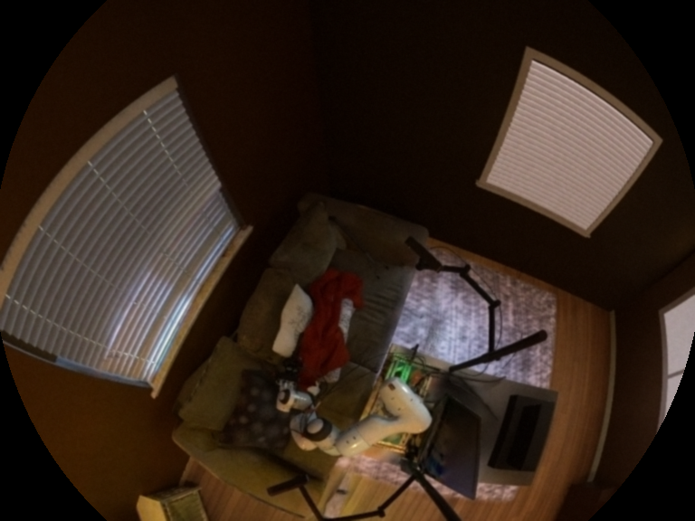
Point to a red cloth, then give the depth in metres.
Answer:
(323, 345), 1.411 metres

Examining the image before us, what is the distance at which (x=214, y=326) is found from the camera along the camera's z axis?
58.12 inches

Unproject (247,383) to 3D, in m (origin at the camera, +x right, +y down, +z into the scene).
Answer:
(-0.557, 0.683, 1.166)

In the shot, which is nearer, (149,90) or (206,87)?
(149,90)

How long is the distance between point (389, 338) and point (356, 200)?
1.568m

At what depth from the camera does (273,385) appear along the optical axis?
1.268 m

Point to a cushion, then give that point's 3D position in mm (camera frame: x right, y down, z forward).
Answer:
(313, 250), at (-223, -68, 1591)

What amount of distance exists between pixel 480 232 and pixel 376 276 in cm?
122.4

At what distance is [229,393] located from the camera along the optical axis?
1.126 meters

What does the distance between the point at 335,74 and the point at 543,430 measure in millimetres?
2702

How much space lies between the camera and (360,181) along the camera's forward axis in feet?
7.637

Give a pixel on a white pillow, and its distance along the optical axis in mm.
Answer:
(303, 312), 1394 mm

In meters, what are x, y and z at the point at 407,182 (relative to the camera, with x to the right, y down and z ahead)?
(0.545, -0.708, 2.090)

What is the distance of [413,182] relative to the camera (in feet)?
6.767

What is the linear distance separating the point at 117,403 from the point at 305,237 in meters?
1.548

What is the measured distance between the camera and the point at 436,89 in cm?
127.5

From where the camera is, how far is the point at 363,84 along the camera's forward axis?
57.39 inches

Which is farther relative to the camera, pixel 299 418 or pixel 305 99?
pixel 305 99

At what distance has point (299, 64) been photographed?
4.201 feet

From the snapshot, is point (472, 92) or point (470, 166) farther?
point (470, 166)
